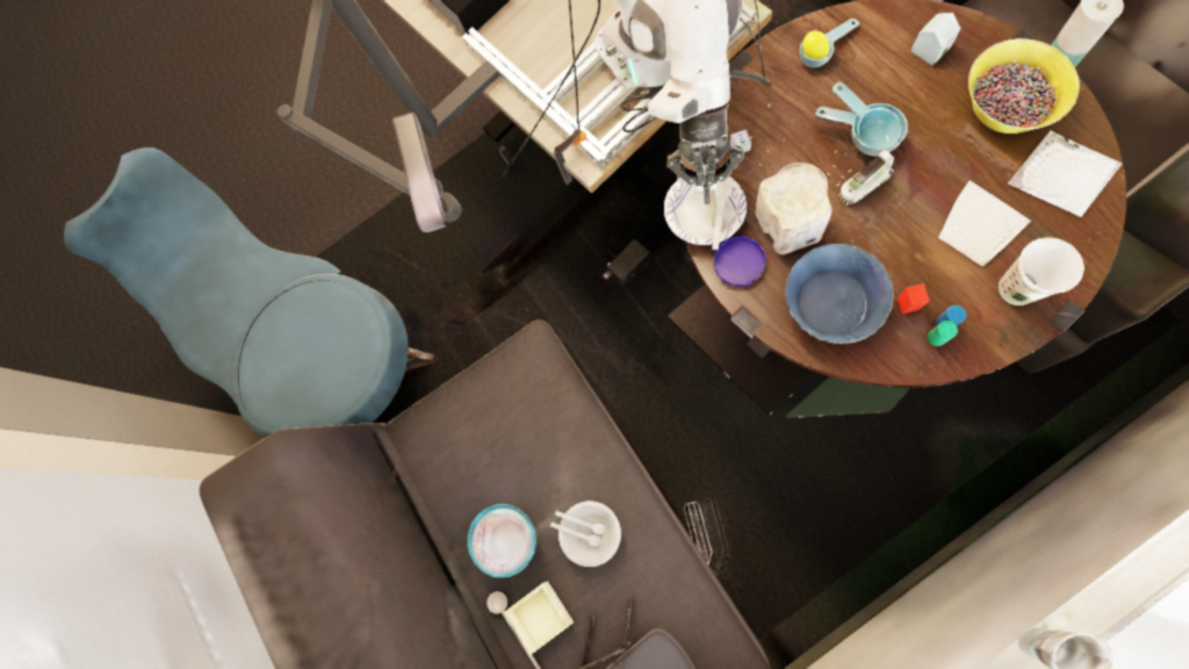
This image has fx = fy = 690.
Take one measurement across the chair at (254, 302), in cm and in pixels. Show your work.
Actual size ~ 97.4 cm
Edge pixels: (117, 172), (377, 418)
Size in pixels = sqrt((377 - 117)**2 + (418 - 172)**2) = 358 px
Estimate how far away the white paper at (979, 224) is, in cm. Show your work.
Actual size ~ 10.9 cm
Edge pixels: (952, 207), (1007, 243)
Size in pixels = sqrt((1007 - 952)**2 + (243 - 207)**2) = 66 px
Depth = focal length * actual size / size in pixels = 690 * 10.9 / 66 = 114.0 cm
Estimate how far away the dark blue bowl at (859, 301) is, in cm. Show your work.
Actual size ~ 17.4 cm
Edge pixels: (784, 293), (892, 293)
Size in pixels = 892 - 784 = 108 px
Depth = focal length * actual size / size in pixels = 690 * 17.4 / 108 = 111.2 cm
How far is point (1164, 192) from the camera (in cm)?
151.5
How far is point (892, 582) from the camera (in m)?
2.06
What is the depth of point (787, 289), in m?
1.17
